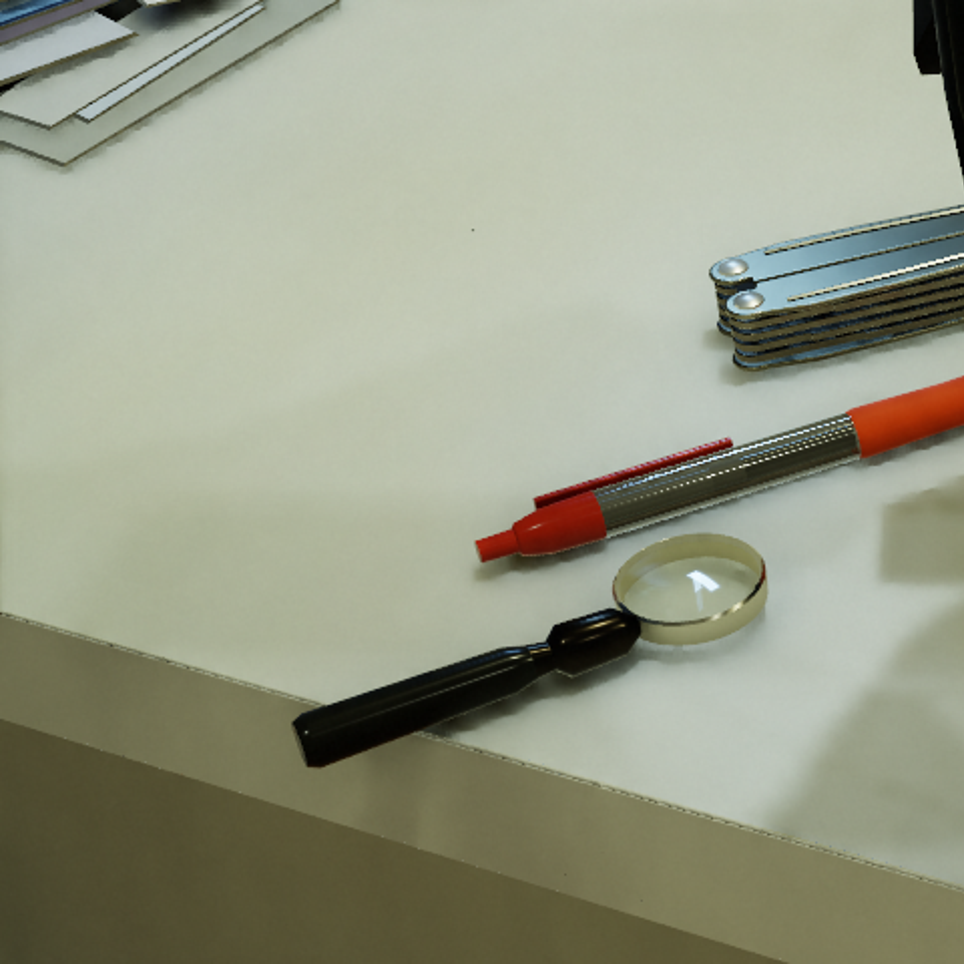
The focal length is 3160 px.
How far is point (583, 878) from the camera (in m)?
0.61
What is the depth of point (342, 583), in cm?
65.7
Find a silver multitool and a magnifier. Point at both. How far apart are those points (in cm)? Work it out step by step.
Silver multitool: pixel (848, 294), depth ≈ 69.3 cm
Magnifier: pixel (689, 577), depth ≈ 62.7 cm
Difference in the image plane ≈ 7.0 cm
Depth difference = 69.3 - 62.7 = 6.6 cm
Straight-line distance = √(difference in the image plane² + depth difference²) = √(7.0² + 6.6²) = 9.6 cm
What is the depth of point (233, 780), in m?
0.66
